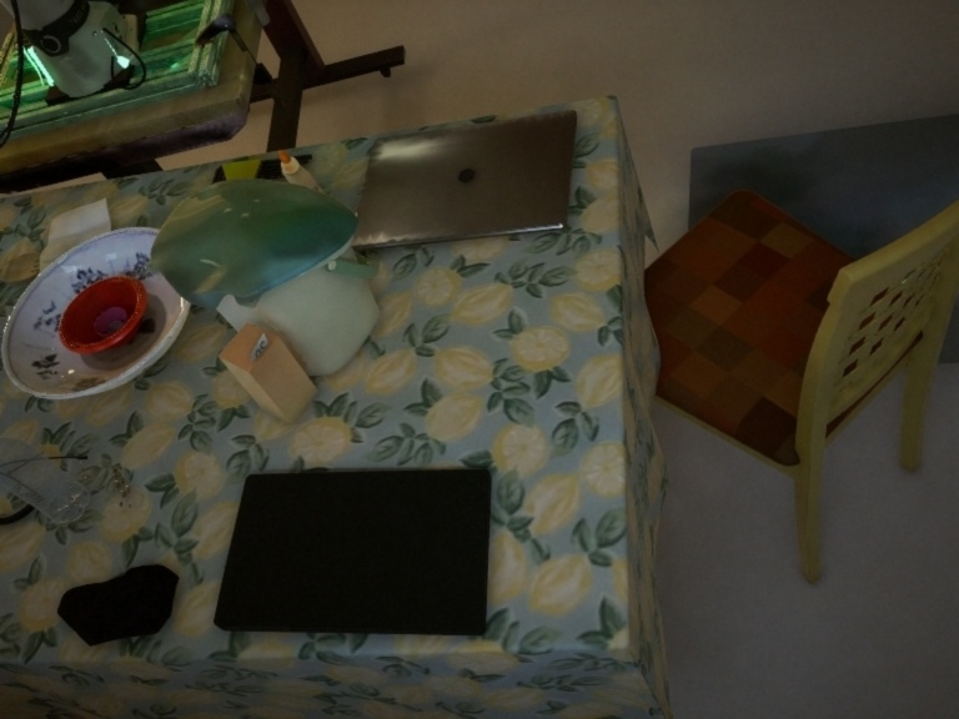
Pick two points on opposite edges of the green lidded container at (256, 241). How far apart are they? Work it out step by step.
True size ≈ 31.5 cm
Edges: (182, 201), (377, 321)
Size in the image = √((377 - 182)² + (321 - 201)²) = 229 px
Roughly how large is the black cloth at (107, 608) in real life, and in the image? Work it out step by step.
True size ≈ 14.9 cm
Edges: (64, 620), (175, 592)
Size in the image = √((175 - 64)² + (620 - 592)²) = 114 px
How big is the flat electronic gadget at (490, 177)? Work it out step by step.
True size ≈ 35.0 cm
Edges: (359, 192), (572, 169)
Size in the image = √((572 - 359)² + (192 - 169)²) = 214 px
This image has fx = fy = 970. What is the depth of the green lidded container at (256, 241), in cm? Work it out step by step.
Depth = focal length × true size / size in the image = 970 × 31.5 / 229 = 133.4 cm
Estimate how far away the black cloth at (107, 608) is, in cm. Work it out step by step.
Depth = focal length × true size / size in the image = 970 × 14.9 / 114 = 126.8 cm
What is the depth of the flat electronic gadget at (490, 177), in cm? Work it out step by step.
Depth = focal length × true size / size in the image = 970 × 35.0 / 214 = 158.6 cm
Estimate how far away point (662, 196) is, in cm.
241.9
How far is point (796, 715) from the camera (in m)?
1.661
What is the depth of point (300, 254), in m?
1.219
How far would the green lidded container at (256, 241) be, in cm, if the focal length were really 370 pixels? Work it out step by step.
Depth = focal length × true size / size in the image = 370 × 31.5 / 229 = 50.9 cm
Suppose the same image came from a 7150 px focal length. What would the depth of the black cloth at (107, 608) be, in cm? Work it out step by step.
Depth = focal length × true size / size in the image = 7150 × 14.9 / 114 = 934.5 cm
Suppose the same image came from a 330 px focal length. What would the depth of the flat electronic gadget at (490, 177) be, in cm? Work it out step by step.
Depth = focal length × true size / size in the image = 330 × 35.0 / 214 = 54.0 cm
